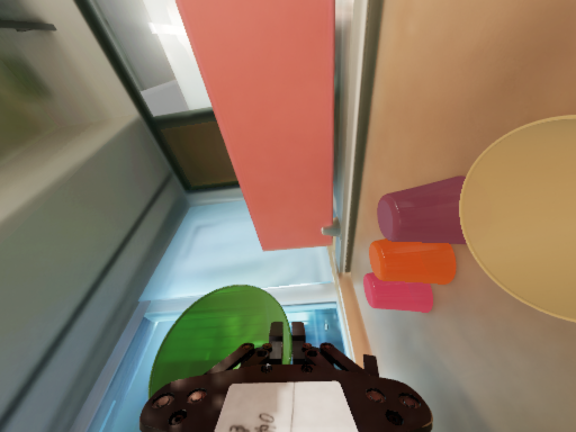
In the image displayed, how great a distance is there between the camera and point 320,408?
6.2cm

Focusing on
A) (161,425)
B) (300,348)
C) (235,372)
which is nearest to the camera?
(161,425)

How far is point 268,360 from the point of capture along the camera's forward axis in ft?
0.308

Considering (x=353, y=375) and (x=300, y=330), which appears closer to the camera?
(x=353, y=375)

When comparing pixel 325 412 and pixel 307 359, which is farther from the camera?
pixel 307 359

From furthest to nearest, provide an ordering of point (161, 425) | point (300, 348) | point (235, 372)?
1. point (300, 348)
2. point (235, 372)
3. point (161, 425)

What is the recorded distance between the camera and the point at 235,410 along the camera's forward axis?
2.41 inches

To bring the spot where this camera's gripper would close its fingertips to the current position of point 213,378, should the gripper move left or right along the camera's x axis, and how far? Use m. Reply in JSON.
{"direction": "left", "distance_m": 0.028}

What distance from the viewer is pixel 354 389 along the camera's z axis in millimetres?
69

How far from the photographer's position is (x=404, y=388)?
0.229 feet

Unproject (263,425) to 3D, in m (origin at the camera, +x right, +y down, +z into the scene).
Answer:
(-0.007, 0.059, 0.056)

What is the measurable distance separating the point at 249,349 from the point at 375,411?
60 millimetres

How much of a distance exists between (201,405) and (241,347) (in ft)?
0.128

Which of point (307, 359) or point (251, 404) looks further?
point (307, 359)

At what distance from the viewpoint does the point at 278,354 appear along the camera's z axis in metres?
0.099

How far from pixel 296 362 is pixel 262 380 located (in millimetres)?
29

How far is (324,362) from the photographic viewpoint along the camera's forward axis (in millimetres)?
89

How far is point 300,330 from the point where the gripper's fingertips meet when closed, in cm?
1.7

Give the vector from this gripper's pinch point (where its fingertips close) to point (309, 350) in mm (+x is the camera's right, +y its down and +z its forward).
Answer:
(11, -11, -32)

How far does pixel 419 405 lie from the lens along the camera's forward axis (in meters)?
0.064

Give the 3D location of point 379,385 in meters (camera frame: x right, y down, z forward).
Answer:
(0.033, 0.061, 0.071)

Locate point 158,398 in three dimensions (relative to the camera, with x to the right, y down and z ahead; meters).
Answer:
(-0.044, 0.061, 0.066)

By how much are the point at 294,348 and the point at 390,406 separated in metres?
0.053

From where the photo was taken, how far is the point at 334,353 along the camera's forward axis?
0.096 m
